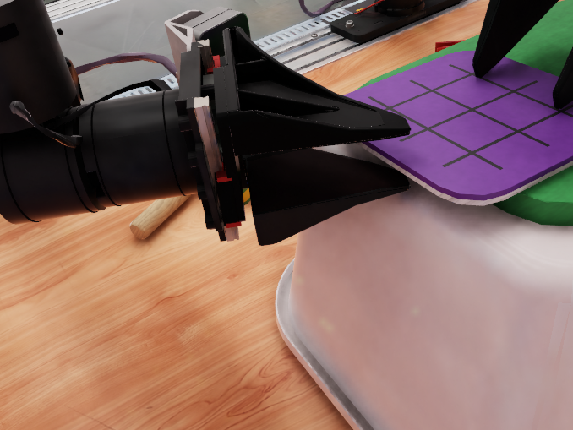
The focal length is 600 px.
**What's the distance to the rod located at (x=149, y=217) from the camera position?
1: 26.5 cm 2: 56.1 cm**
2

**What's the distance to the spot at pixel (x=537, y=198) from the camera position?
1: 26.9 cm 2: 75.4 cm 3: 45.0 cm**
1

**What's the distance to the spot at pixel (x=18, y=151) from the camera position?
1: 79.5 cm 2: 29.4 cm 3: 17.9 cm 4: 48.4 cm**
2

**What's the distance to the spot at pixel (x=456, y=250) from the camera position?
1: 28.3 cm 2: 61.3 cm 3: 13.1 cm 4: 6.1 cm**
1

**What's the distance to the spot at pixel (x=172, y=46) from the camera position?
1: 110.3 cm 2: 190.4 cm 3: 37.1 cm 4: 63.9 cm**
3

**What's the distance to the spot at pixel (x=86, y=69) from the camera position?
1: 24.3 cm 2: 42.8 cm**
2

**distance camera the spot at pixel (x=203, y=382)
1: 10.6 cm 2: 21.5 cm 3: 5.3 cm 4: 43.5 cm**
4

